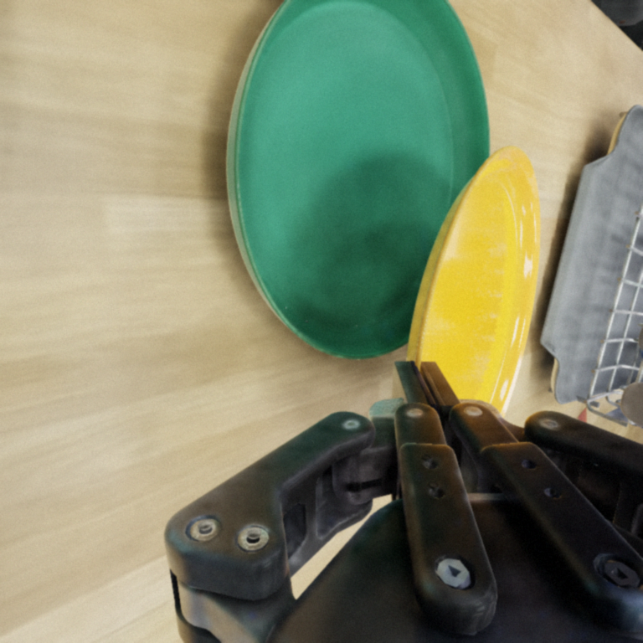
[request] Tell me how far into the scene pixel (375, 334) sits, measured from the camera.
[reply] 26.2 centimetres
[request] Please tell me the depth of pixel (237, 218) as seen from the camera.
[reply] 17.1 centimetres
[request] Which is the more distant of pixel (417, 617) and the yellow plate at pixel (470, 272)?
[reply] The yellow plate at pixel (470, 272)
[request] How far is pixel (146, 110) from me, looking through this camera?
[reply] 15.9 centimetres
[request] Give me the range from the camera to pixel (27, 280).
[reply] 14.7 centimetres
[request] Give me the depth of pixel (212, 308).
[reply] 19.5 centimetres
[request] Pixel (27, 280) to the yellow plate at pixel (470, 272), how far?
[reply] 18.2 centimetres
[request] Distance from pixel (209, 206) to pixel (146, 110)?
[reply] 4.1 centimetres
